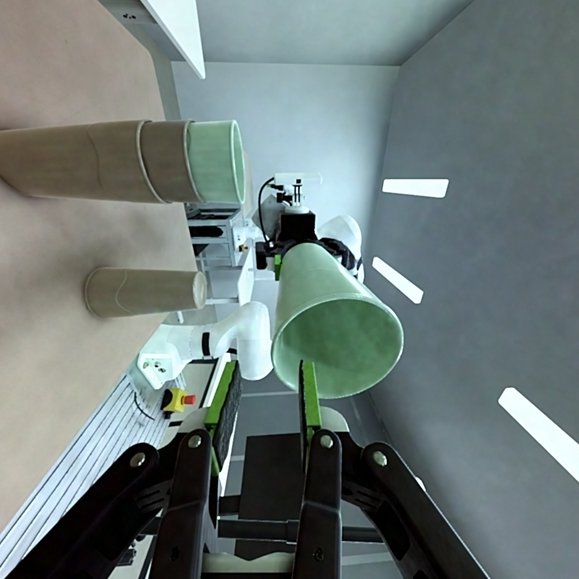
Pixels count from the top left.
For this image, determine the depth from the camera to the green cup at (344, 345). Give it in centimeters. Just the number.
20
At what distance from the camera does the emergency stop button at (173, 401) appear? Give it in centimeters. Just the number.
79
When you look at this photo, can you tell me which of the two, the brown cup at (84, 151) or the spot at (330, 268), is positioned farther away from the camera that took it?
brown cup at (84, 151)
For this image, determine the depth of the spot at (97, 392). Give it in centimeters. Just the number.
35
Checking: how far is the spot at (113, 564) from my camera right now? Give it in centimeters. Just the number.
7
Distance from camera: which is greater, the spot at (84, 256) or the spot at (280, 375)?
spot at (84, 256)
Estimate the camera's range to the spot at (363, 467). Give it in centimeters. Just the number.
8
